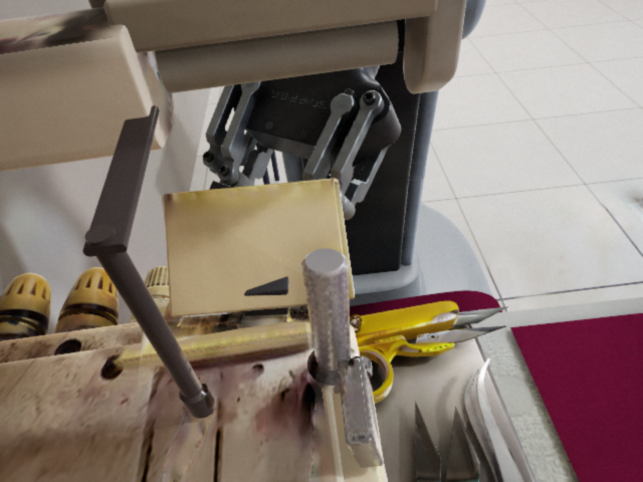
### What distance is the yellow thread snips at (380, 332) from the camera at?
23.6 centimetres

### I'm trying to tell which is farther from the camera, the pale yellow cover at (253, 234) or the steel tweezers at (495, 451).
The steel tweezers

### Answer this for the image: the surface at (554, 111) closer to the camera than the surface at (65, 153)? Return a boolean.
False

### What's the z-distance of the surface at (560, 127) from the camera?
179.6 centimetres

